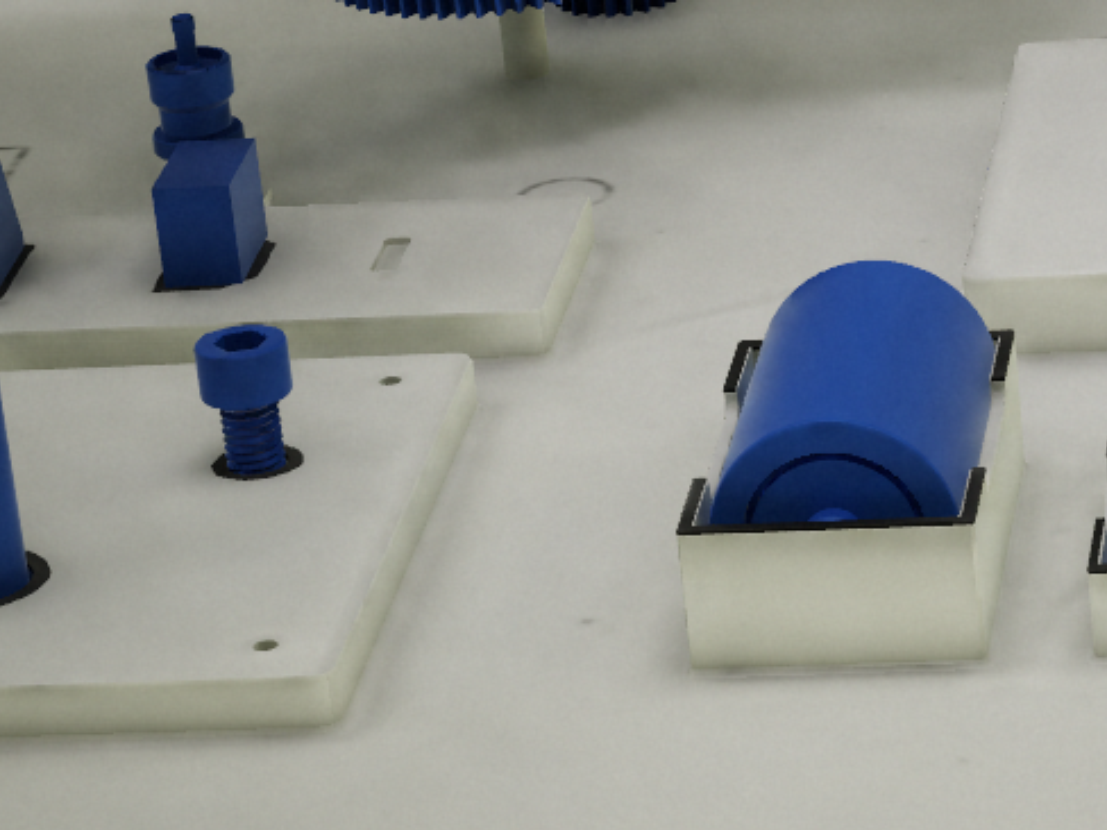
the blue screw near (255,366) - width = 12 mm
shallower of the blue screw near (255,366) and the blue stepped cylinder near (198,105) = the blue screw
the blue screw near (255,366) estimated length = 20 mm
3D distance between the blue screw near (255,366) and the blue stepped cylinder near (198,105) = 129 mm
